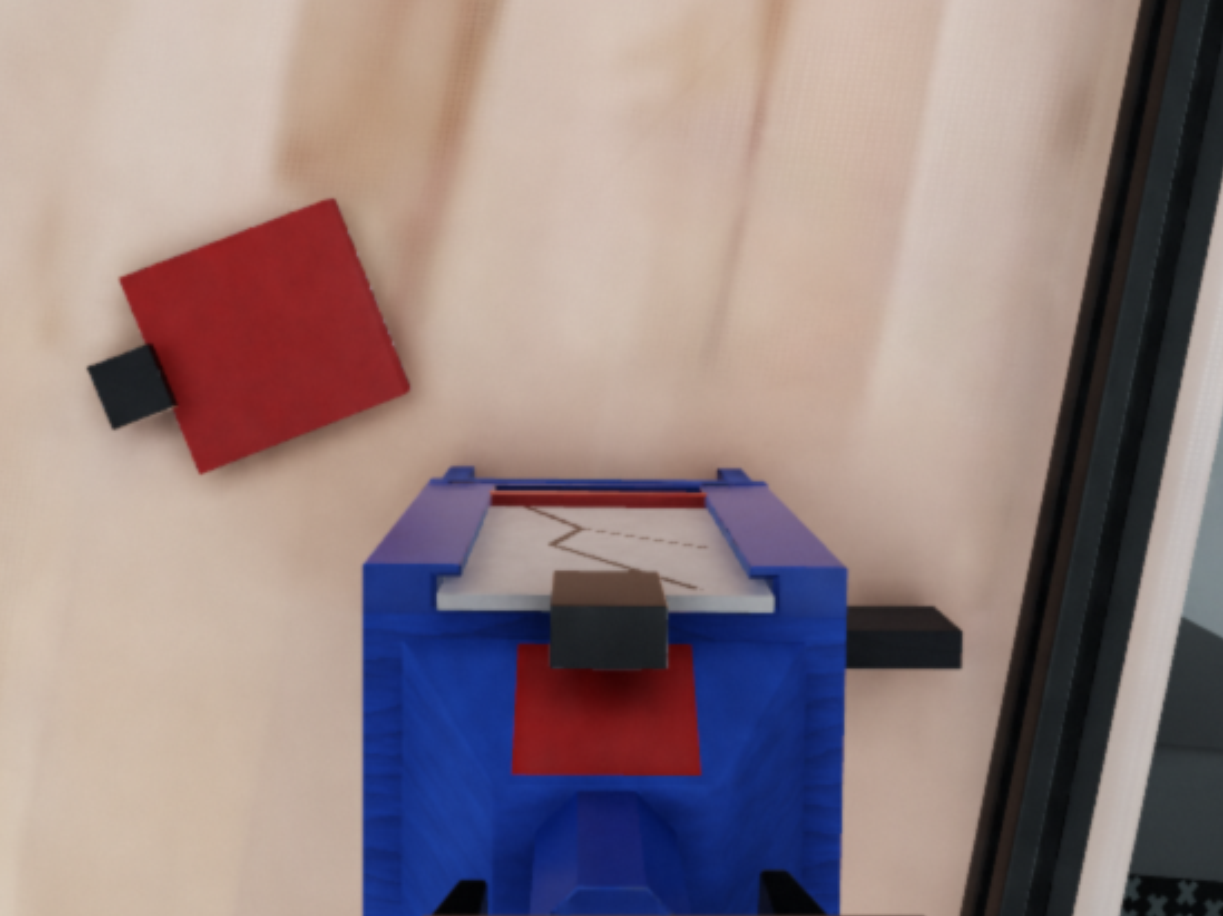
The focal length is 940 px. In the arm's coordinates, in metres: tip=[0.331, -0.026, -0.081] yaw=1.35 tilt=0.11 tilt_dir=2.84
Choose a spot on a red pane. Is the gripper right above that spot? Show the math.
Red pane: pixel (241, 310)
Spot straight below the gripper: (615, 883)
Offset right in the picture ≈ -0.096 m
Offset up in the picture ≈ 0.089 m
Picture right, in the arm's axes = (cos(yaw), sin(yaw)) = (cos(1.35), sin(1.35)) = (0.219, 0.976)
Picture up, in the arm's axes = (-sin(yaw), cos(yaw)) = (-0.976, 0.219)
Move = offset right × picture right + offset up × picture up = -0.096 × (0.219, 0.976) + 0.089 × (-0.976, 0.219) = (-0.108, -0.074) m
Target = tip + move = (0.331, -0.026) + (-0.108, -0.074) = (0.223, -0.100) m
Distance to move = √((-0.108)² + (-0.074)²) = 0.131 m
Lined up (within 0.02 m)? 0.131 ≥ 0.02, so no
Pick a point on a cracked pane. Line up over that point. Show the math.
Cracked pane: pixel (636, 562)
Spot straight below the gripper: (615, 883)
Offset right in the picture ≈ 0.006 m
Offset up in the picture ≈ 0.043 m
Picture right, in the arm's axes = (cos(yaw), sin(yaw)) = (cos(1.35), sin(1.35)) = (0.219, 0.976)
Picture up, in the arm's axes = (-sin(yaw), cos(yaw)) = (-0.976, 0.219)
Move = offset right × picture right + offset up × picture up = 0.006 × (0.219, 0.976) + 0.043 × (-0.976, 0.219) = (-0.041, 0.015) m
Target = tip + move = (0.331, -0.026) + (-0.041, 0.015) = (0.290, -0.011) m
Distance to move = √((-0.041)² + 0.015²) = 0.044 m
Lined up before the move (within 0.02 m)? 0.044 ≥ 0.02, so no
